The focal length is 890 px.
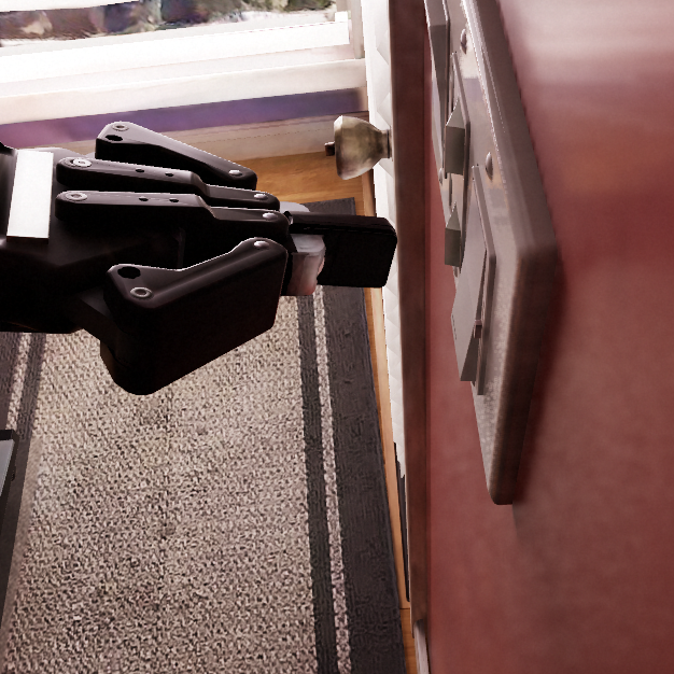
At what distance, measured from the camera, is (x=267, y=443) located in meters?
1.550

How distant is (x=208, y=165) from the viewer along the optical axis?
0.976ft

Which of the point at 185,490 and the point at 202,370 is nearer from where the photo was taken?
the point at 185,490

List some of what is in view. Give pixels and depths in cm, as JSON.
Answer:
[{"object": "light switch plate", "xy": [510, 196], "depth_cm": 19.0}]

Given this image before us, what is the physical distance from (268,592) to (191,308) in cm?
124.0

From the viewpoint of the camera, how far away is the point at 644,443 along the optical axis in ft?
0.426

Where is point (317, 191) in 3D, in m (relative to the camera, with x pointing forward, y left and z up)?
(1.897, 0.042, 0.311)

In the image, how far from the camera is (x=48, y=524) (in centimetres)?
149.7

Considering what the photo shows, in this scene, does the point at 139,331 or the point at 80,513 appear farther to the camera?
the point at 80,513

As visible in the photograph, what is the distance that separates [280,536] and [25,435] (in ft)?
1.690

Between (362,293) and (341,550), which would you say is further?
(362,293)

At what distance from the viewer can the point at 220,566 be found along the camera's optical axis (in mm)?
1429

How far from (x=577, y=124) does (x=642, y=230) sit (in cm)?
3.8

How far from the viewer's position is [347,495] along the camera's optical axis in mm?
1480

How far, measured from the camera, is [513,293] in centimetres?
19.4

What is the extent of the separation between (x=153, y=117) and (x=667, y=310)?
1.870 m

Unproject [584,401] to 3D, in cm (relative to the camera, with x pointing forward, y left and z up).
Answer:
(16.6, -4.6, -1.2)

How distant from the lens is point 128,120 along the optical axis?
187.6cm
